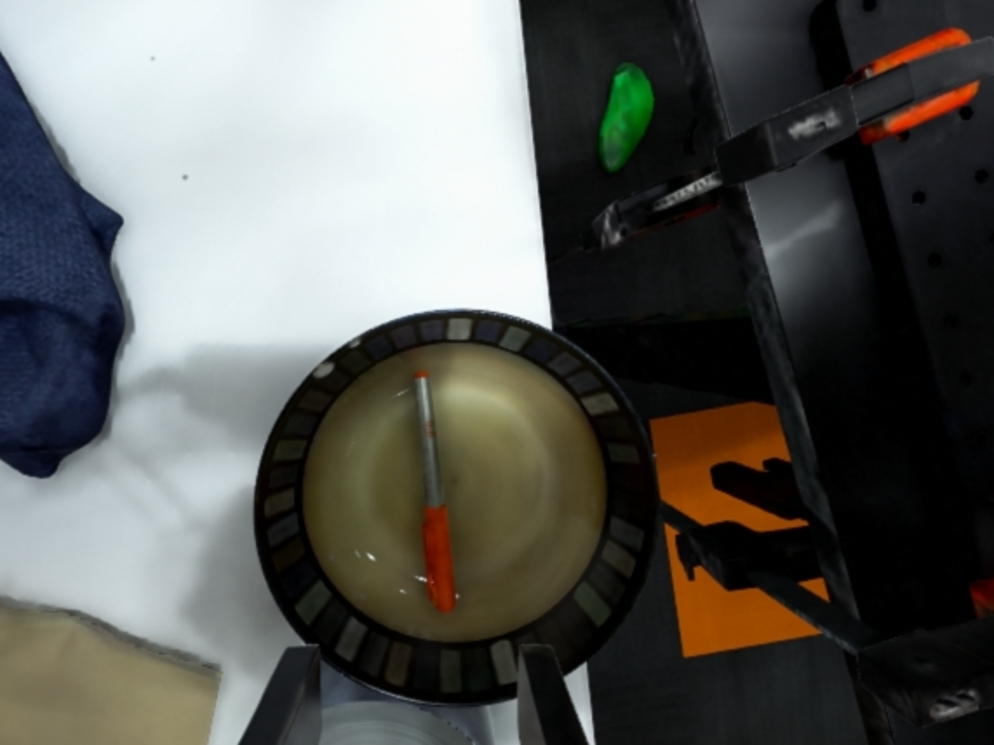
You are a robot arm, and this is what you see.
Does the spot at pixel <180, 493> appear on the left or right relative to the tool tip?
Left.

Compute the distance along the gripper's forward axis from the finger tips to the spot at pixel <49, 319>.
13.6 cm.

Please say distance from gripper finger tip until the spot at pixel <779, 274>.
20.3 cm.

I need to point straight at the spot at pixel <49, 319>. How much left/right, how much up/down?
Left 20.4 cm; up 8.5 cm.

